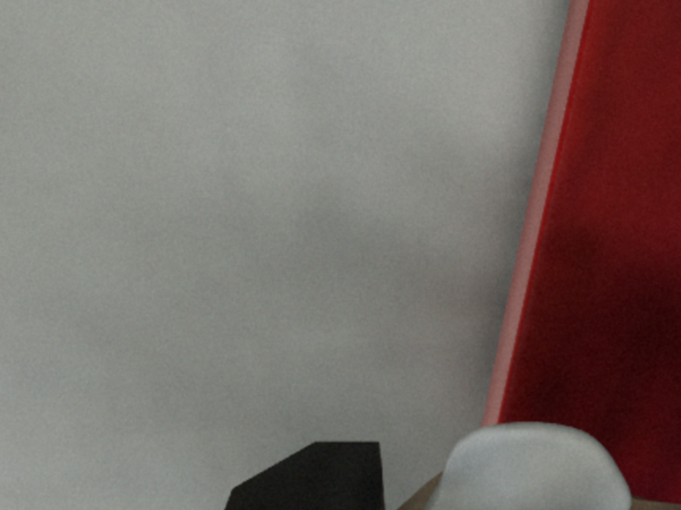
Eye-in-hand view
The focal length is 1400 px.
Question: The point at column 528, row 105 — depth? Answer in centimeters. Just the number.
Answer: 15.9

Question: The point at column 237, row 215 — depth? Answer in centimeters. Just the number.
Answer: 17.0

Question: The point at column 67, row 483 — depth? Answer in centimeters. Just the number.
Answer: 19.9

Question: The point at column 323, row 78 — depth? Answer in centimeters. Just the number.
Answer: 15.9

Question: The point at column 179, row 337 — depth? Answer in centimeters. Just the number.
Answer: 18.2

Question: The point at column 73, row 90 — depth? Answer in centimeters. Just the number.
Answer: 16.2

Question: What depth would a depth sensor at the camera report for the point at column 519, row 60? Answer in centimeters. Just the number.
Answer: 15.5

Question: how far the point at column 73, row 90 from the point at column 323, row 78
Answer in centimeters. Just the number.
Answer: 2.8

